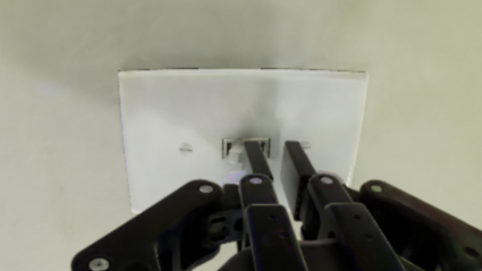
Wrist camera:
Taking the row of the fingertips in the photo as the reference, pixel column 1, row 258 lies below it.
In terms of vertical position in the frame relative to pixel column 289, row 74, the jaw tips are further down.
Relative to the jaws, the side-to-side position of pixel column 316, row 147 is 1 in right.
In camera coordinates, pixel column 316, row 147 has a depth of 7 in.
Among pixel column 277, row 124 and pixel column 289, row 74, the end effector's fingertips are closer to pixel column 277, row 124.
